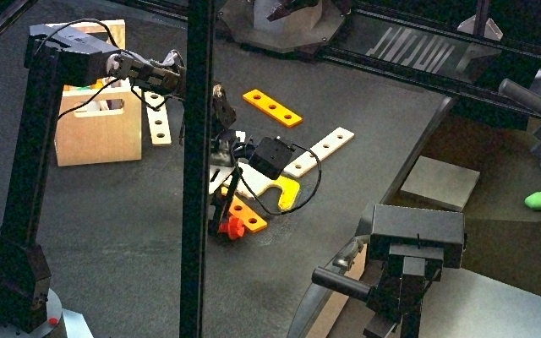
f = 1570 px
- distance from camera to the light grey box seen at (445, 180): 271 cm
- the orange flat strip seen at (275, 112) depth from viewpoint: 251 cm
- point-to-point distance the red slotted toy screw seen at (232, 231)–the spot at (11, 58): 59 cm
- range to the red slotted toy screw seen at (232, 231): 224 cm
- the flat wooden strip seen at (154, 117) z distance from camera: 248 cm
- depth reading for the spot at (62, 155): 237 cm
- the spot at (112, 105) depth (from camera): 241 cm
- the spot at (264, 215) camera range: 231 cm
